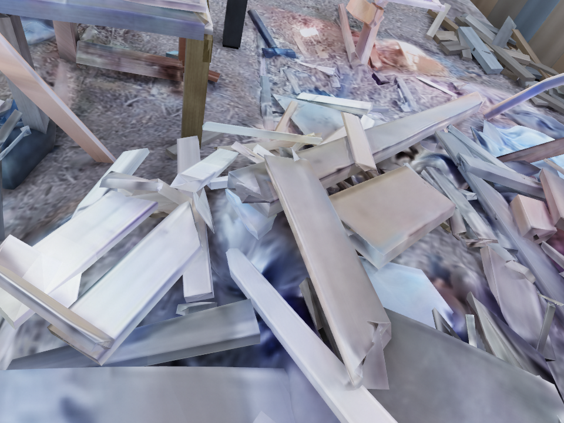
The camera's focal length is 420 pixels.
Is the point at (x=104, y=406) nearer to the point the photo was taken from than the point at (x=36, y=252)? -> Yep
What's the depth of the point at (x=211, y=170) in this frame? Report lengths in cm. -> About 67.4 cm
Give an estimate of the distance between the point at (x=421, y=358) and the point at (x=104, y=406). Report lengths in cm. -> About 35.6 cm
